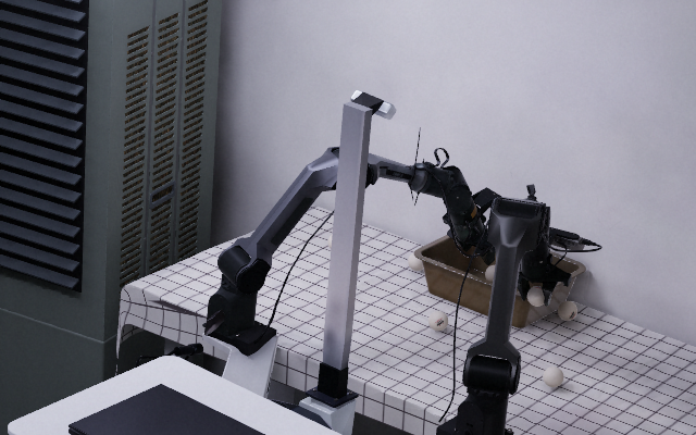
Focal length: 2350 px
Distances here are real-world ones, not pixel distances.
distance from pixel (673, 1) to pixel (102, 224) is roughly 129 cm
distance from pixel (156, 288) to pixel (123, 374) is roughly 55 cm
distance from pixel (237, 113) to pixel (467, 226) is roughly 81 cm
